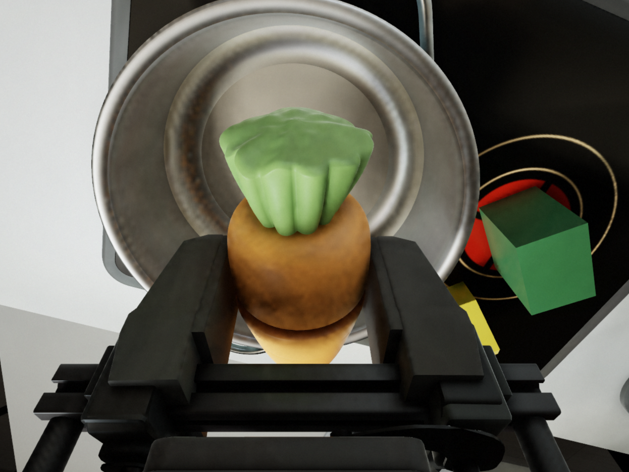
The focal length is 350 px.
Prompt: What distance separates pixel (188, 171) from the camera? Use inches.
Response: It's 6.3 inches away.

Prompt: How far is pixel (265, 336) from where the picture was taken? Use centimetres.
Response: Somewhere near 9.0 centimetres.

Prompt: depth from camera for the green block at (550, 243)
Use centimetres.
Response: Its depth is about 13.7 centimetres.

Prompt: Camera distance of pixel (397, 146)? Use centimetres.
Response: 15.4 centimetres.

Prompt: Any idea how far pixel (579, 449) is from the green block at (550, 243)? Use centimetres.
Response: They're about 156.8 centimetres apart.

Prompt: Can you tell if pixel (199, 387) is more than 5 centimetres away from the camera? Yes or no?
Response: Yes.

